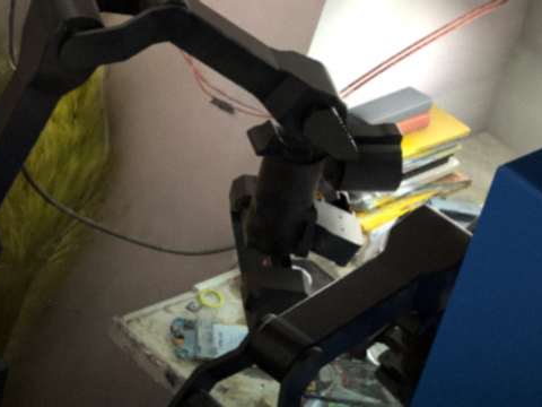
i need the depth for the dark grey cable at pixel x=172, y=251 2.42 m
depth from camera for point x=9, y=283 2.56 m
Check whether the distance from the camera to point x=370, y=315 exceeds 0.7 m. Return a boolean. True
